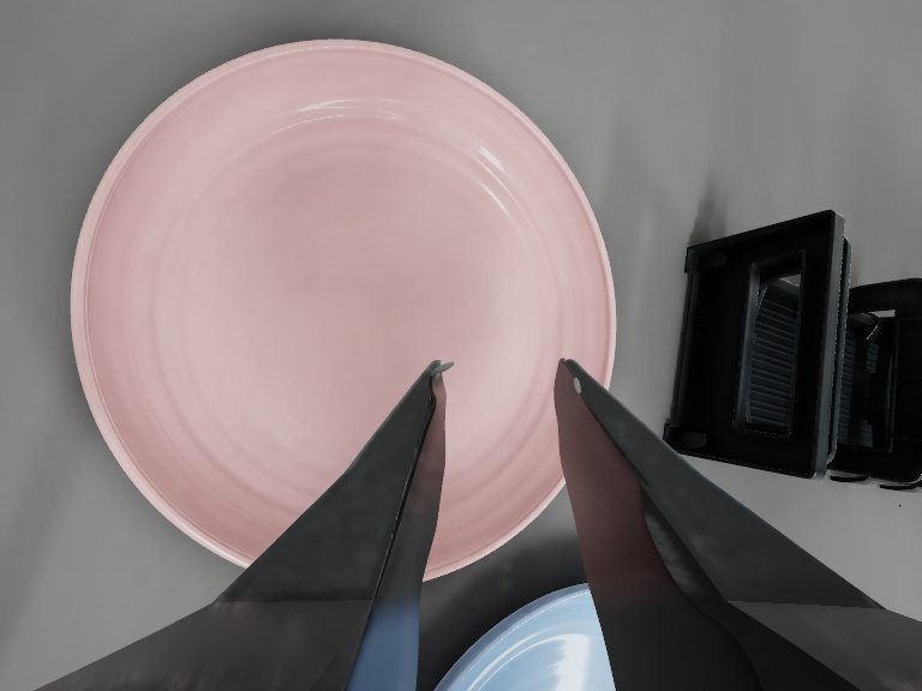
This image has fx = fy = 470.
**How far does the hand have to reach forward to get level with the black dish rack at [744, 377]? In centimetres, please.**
around 10.4 cm

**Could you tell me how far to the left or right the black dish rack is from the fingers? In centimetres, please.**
13.3 cm right

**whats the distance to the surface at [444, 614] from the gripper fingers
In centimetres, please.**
around 15.3 cm

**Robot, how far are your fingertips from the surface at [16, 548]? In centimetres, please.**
around 16.6 cm

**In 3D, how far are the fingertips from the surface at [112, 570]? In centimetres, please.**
around 15.3 cm

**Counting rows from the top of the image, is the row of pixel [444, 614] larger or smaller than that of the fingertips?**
larger

